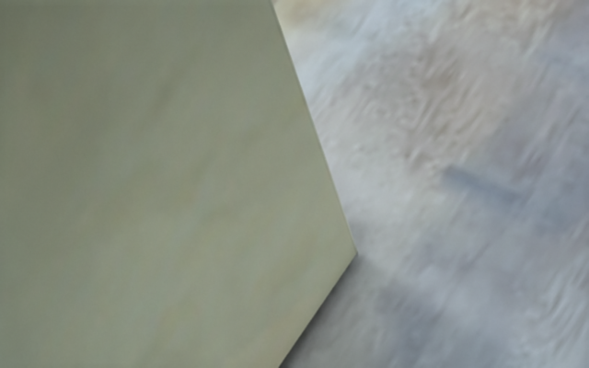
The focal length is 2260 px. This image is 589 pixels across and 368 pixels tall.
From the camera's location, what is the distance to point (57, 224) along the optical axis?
1.463ft

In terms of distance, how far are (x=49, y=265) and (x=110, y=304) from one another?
0.04 metres

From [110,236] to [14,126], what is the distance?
6.1 centimetres

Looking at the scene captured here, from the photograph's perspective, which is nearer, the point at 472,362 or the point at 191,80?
the point at 191,80

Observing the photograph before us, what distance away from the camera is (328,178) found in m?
0.58

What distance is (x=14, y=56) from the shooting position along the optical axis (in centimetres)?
40.6

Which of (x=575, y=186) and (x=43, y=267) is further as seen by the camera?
(x=575, y=186)

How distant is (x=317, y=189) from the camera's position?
57.2 centimetres

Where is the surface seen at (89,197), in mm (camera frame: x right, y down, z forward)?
(-41, 3, 454)

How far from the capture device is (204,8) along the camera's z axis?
0.47m

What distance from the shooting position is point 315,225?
1.904ft

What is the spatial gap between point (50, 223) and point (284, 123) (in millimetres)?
106

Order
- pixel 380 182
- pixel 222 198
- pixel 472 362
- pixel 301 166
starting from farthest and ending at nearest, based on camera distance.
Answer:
pixel 380 182
pixel 472 362
pixel 301 166
pixel 222 198

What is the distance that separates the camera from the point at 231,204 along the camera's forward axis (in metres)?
0.52

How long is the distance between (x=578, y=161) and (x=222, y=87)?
171 mm

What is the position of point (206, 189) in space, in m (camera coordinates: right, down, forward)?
(-0.020, 0.001, 0.507)

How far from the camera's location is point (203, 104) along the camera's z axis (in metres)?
0.49

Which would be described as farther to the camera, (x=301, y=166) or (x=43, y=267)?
(x=301, y=166)

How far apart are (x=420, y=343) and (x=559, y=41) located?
0.371 feet

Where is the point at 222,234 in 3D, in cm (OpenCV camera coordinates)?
(-1.7, 1.2, 52.5)

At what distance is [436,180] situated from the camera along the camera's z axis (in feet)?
2.09

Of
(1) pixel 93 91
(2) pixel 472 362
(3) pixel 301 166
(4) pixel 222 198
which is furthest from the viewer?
(2) pixel 472 362

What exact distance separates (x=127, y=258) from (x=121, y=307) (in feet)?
0.04
